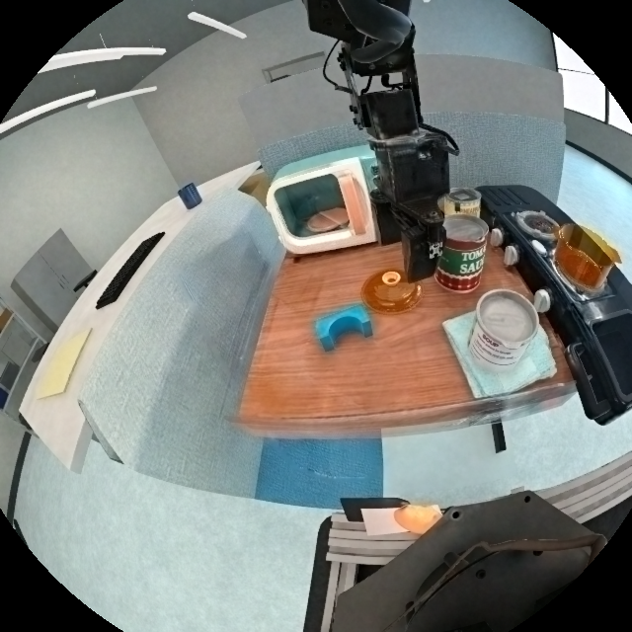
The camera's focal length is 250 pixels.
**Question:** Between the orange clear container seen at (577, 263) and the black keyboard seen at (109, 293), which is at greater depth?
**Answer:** black keyboard

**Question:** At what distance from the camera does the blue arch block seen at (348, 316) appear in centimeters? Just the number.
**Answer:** 29.3

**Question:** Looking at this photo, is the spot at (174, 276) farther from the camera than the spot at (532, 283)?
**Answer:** Yes

